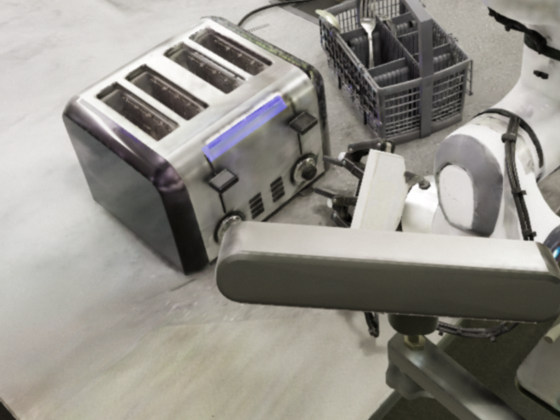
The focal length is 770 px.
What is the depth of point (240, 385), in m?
0.91
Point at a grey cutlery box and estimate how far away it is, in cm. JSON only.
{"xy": [422, 62], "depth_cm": 106.6}
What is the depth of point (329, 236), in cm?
39.0
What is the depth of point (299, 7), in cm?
145.0
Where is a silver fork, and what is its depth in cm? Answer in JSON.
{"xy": [370, 21], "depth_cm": 119.3}
